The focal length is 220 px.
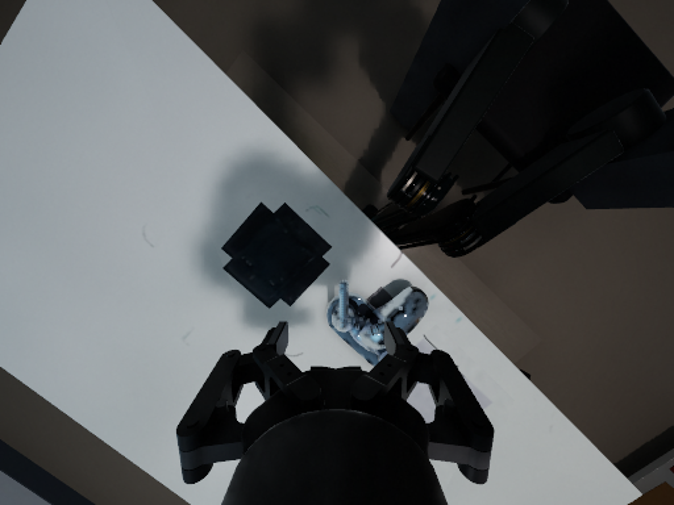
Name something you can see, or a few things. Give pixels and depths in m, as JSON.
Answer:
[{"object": "chrome faucet", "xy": [363, 325], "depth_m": 0.312}]

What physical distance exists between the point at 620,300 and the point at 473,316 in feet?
2.352

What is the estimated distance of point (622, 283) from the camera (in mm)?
1062

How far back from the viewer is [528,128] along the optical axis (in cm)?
57.7

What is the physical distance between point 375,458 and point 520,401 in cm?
46.0

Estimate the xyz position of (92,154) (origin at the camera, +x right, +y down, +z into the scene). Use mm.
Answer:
(-344, -138, 307)

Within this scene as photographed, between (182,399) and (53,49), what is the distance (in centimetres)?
53.6

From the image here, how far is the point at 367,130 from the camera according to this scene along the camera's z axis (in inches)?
38.16

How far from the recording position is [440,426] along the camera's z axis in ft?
0.333

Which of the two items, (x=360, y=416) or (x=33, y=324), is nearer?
(x=360, y=416)

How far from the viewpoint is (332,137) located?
97.6 cm

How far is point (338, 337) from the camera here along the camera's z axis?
0.347 metres

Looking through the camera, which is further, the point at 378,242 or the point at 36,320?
the point at 36,320

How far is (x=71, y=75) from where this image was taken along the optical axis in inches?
11.44

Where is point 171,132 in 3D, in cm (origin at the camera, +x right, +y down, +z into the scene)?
(-22.8, -16.6, 30.0)

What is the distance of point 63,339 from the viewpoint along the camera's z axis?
35.7cm

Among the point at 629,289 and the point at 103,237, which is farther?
the point at 629,289

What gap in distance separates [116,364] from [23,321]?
161 mm
